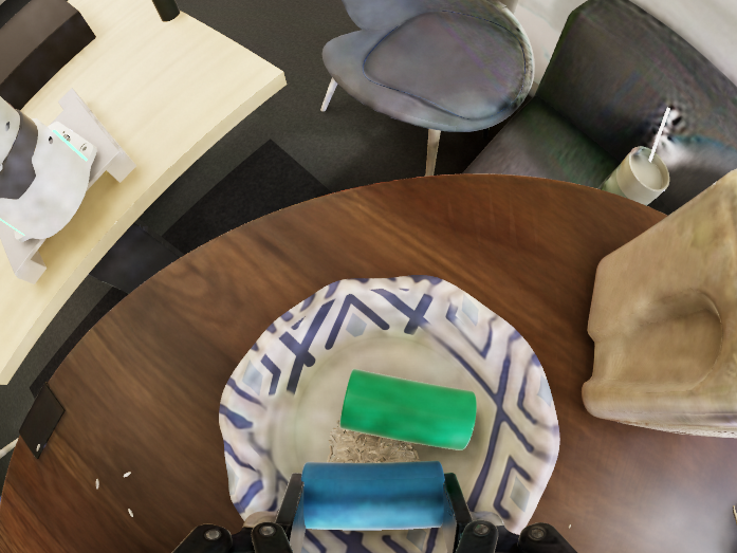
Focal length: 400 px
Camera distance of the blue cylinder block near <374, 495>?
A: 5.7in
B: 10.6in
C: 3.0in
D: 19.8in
A
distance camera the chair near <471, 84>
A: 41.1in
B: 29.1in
A
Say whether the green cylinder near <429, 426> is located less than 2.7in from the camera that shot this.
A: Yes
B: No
B
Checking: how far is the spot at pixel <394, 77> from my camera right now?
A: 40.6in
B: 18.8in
A
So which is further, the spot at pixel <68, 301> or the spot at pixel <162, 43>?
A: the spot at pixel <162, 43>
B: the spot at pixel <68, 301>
B
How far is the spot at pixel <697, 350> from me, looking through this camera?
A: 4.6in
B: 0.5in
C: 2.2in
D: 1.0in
A
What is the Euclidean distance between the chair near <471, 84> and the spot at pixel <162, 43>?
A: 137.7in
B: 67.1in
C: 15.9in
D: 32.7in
D
